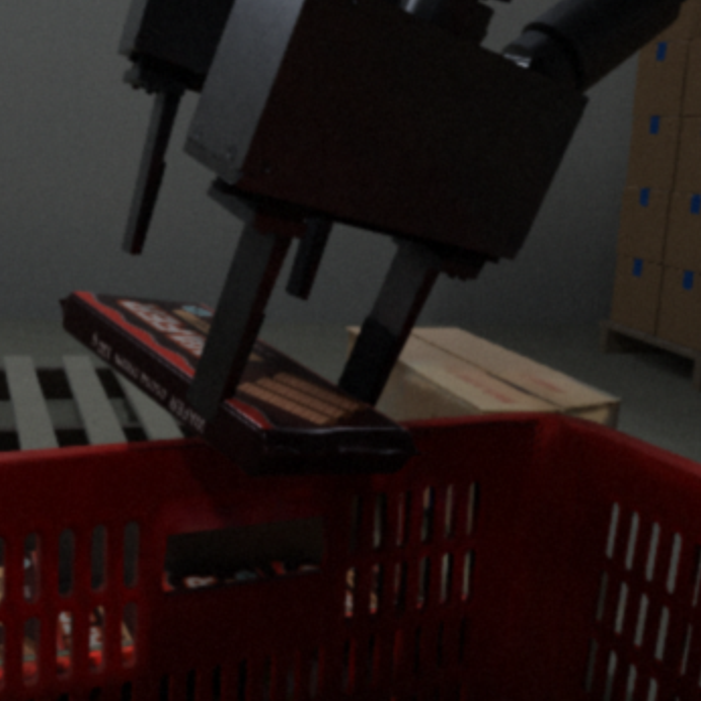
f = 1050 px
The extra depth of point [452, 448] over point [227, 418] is 15.3 centimeters.
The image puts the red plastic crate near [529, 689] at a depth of 63.5 centimeters.
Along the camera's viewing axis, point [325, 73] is 38.2 centimeters out.
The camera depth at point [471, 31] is 41.7 centimeters.
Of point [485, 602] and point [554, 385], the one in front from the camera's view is point [485, 602].
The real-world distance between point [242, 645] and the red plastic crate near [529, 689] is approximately 19.4 centimeters.
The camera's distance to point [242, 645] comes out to 54.6 centimeters.
